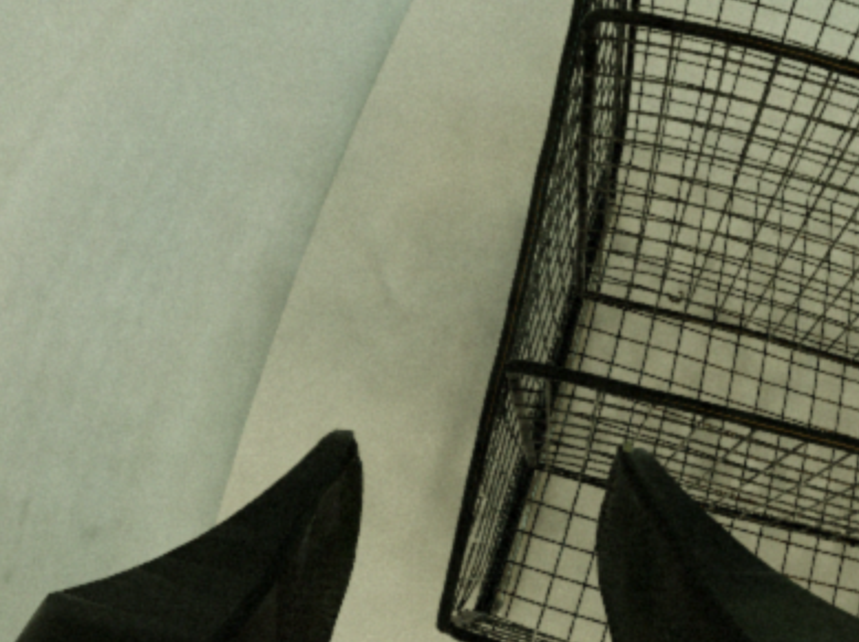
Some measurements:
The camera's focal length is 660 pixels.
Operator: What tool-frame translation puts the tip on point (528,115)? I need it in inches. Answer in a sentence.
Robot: Move 0.9 inches right, 1.7 inches up and 11.7 inches forward.
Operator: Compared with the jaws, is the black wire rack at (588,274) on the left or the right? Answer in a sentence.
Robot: I'd say right.
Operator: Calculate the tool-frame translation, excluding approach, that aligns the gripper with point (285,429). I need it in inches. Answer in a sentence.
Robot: To center point (285,429) on the tool axis, the gripper moves 4.0 inches left and 3.8 inches down.
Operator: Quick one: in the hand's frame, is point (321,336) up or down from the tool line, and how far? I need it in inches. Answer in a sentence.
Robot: The gripper's vertical error to point (321,336), expressed in its own frame, is 2.4 inches down.
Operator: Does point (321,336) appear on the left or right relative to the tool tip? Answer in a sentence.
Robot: The answer is left.
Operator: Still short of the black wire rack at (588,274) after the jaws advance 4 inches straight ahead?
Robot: yes
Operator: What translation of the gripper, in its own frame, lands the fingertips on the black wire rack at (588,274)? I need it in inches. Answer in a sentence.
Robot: Measured from the fingertips in the gripper frame, the black wire rack at (588,274) lies 1.7 inches right, 0.6 inches down and 6.7 inches forward.
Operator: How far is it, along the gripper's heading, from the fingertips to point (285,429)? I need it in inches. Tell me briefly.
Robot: Something like 6.8 inches.
